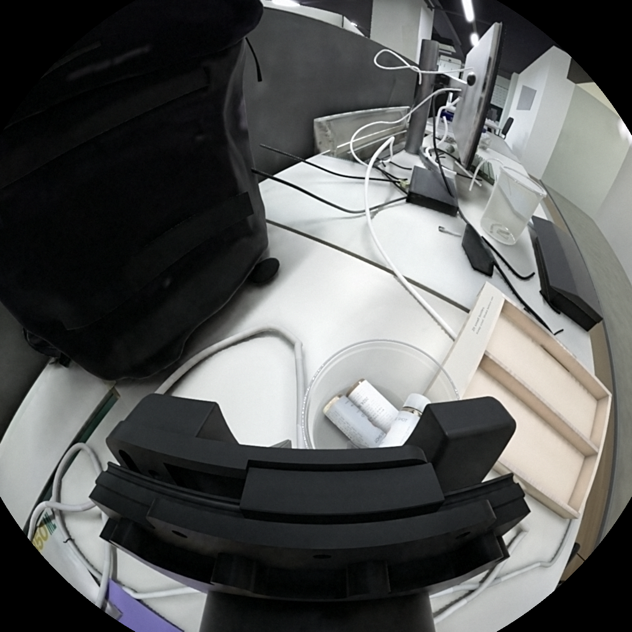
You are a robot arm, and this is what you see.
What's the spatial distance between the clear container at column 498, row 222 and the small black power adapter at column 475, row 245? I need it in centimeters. They're about 9.3 centimeters apart.
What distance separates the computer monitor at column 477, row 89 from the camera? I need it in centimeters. That's 30.1 centimeters.
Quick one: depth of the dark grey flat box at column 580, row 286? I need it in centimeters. Depth: 27.1 centimeters.
